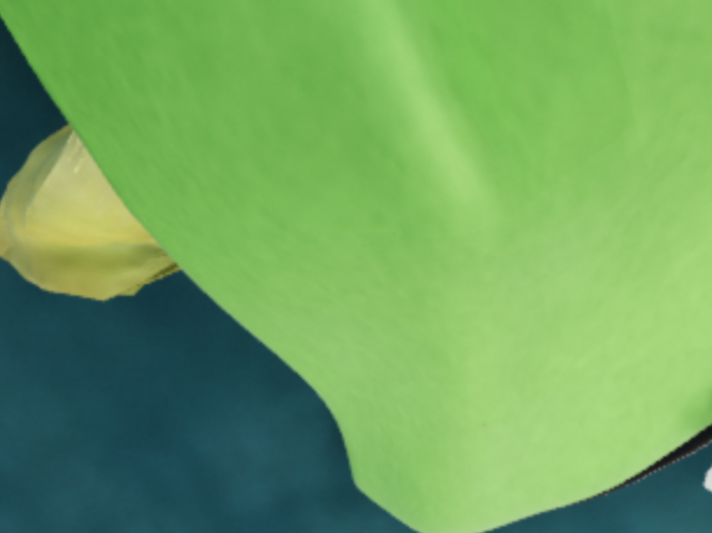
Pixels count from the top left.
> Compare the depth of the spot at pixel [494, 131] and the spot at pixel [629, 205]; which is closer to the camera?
spot at pixel [494, 131]
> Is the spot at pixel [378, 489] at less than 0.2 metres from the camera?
No.
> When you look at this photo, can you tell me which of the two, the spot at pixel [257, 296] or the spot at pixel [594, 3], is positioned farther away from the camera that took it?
spot at pixel [257, 296]
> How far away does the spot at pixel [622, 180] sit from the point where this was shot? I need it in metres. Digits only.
0.167
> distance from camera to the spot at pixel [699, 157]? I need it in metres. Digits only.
0.175
